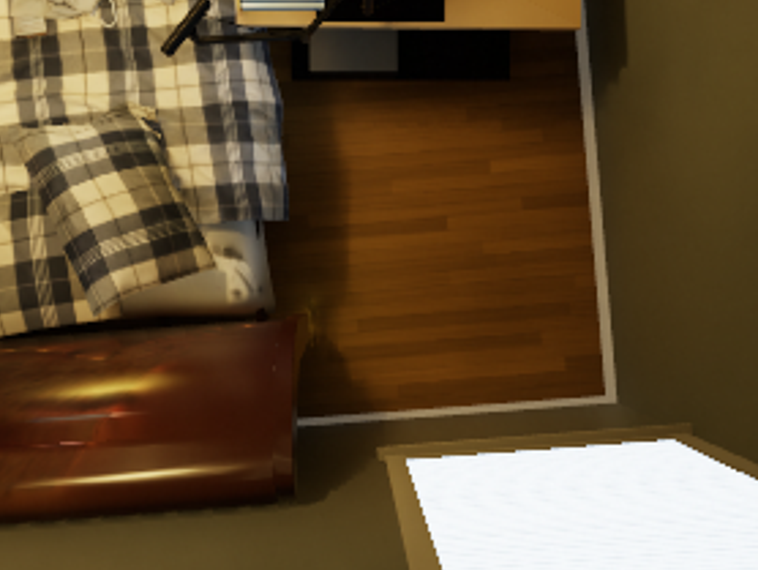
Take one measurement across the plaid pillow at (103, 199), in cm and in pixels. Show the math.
True size: about 39.0 cm
Opposite edges: (52, 221), (169, 173)
Size in the image = sqrt((169 - 52)^2 + (221 - 173)^2) = 126 px
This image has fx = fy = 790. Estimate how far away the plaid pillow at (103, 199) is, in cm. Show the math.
Depth = focal length * true size / size in the image = 790 * 39.0 / 126 = 244.5 cm
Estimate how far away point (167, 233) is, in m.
2.49
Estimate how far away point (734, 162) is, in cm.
211.6
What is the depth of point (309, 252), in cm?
330.6
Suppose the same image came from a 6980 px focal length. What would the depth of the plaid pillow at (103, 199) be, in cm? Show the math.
Depth = focal length * true size / size in the image = 6980 * 39.0 / 126 = 2160.5 cm
